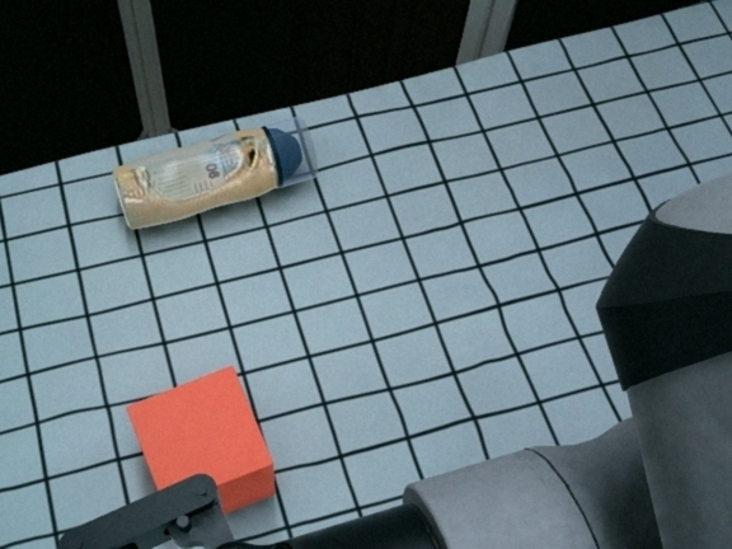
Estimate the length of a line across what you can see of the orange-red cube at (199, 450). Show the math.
Actual size ≈ 6.7 cm
Endpoints: (150, 470), (259, 427)
Size in the image = √((259 - 150)² + (470 - 427)²) = 117 px
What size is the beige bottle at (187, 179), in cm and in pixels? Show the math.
Actual size ≈ 11.5 cm
Endpoints: (119, 200), (278, 153)
Size in the image = √((278 - 119)² + (200 - 153)²) = 166 px
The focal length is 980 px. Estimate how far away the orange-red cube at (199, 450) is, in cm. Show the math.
Depth = focal length · actual size / size in the image = 980 · 6.7 / 117 = 56.1 cm
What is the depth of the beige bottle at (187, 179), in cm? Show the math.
Depth = focal length · actual size / size in the image = 980 · 11.5 / 166 = 67.9 cm
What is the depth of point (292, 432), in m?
0.644
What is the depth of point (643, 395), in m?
0.263
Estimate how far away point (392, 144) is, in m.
0.752
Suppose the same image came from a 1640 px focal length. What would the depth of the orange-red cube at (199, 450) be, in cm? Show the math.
Depth = focal length · actual size / size in the image = 1640 · 6.7 / 117 = 93.9 cm
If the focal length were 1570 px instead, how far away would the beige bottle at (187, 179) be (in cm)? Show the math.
Depth = focal length · actual size / size in the image = 1570 · 11.5 / 166 = 108.8 cm
